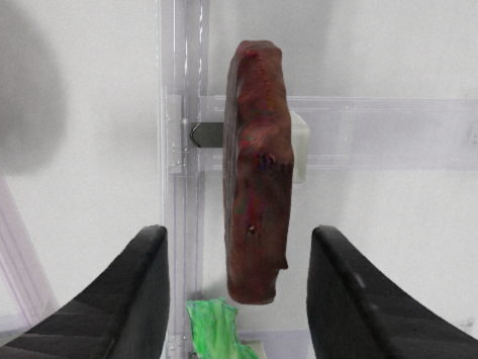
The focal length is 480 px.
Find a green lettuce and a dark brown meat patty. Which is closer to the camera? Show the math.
Green lettuce: at (214, 328), depth ≈ 23.9 cm
Dark brown meat patty: at (256, 73), depth ≈ 14.0 cm
Comparison: 14.0 < 23.9
Answer: dark brown meat patty
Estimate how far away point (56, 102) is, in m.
0.208
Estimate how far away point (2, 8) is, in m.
0.191
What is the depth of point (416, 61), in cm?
21.5
